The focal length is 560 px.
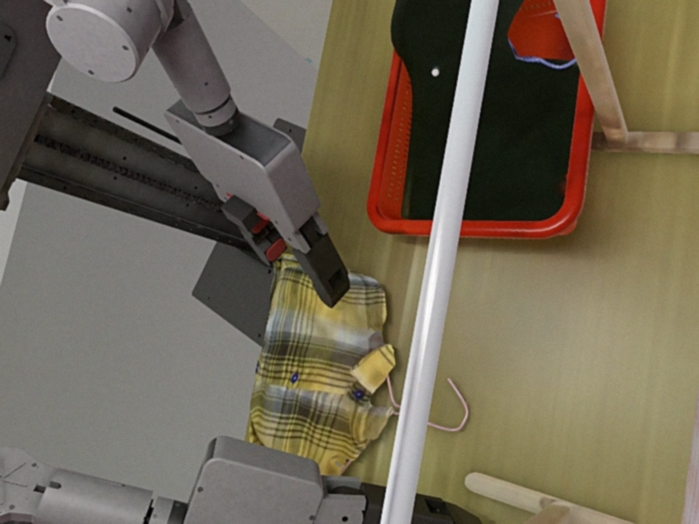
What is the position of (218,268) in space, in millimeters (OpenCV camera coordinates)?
(-335, 18, 1428)

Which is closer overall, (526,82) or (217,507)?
(217,507)

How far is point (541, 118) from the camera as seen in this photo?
0.688 metres

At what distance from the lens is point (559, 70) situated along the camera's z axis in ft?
2.256

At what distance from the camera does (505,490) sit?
0.656m

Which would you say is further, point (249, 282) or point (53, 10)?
point (249, 282)

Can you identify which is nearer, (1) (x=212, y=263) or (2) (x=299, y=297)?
(2) (x=299, y=297)

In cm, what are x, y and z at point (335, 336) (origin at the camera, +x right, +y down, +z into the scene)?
(-2.0, 10.5, 78.8)

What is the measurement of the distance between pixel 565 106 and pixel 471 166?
0.131m

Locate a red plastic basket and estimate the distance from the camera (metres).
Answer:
(384, 219), 0.698 metres

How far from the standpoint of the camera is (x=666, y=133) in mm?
644

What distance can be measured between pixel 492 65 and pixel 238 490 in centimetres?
56.5

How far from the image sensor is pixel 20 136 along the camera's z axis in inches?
22.87

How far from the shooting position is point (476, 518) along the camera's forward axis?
1.910ft

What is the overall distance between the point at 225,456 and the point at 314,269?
0.845 feet

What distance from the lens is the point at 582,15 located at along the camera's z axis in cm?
43.4

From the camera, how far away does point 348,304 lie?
785 mm

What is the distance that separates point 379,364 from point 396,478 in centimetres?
48.7

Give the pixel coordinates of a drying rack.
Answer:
(421, 380)
